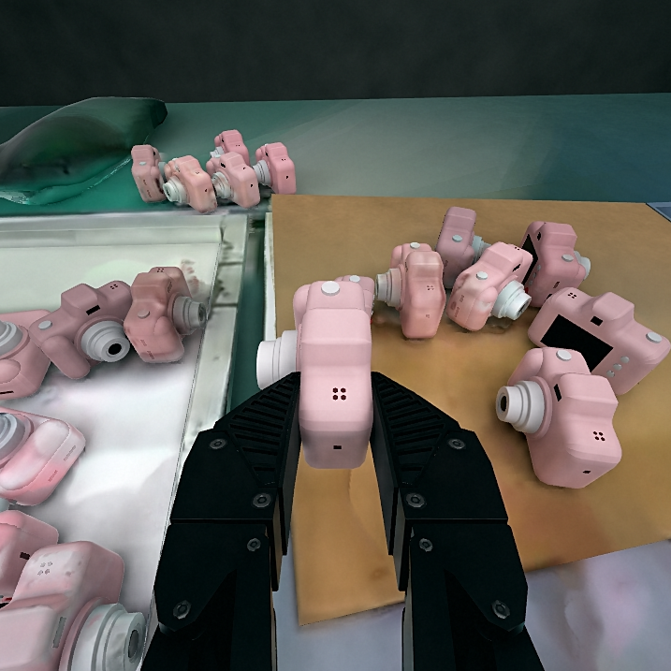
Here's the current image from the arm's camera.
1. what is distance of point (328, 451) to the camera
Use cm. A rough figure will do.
14 cm
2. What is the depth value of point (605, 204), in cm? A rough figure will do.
48 cm
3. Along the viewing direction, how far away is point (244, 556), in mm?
72 mm
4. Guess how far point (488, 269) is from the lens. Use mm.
296 mm
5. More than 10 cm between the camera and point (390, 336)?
Yes
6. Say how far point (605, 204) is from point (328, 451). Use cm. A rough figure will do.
54 cm
